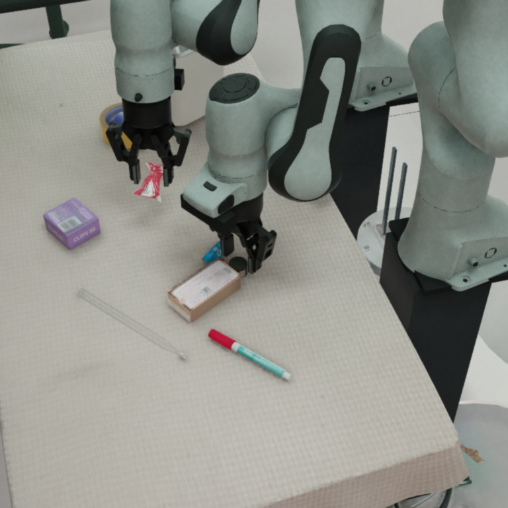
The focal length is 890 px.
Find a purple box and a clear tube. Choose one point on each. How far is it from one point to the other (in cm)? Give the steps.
Purple box: pixel (76, 217), depth ≈ 150.0 cm
Clear tube: pixel (139, 327), depth ≈ 136.3 cm
Offset in the image plane ≈ 21.7 cm
Depth offset = 150.0 − 136.3 = 13.7 cm
Total distance = √(offset in the image plane² + depth offset²) = √(21.7² + 13.7²) = 25.7 cm
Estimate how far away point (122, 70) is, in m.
1.307
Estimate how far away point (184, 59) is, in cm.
162.5
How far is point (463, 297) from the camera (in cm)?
149.6
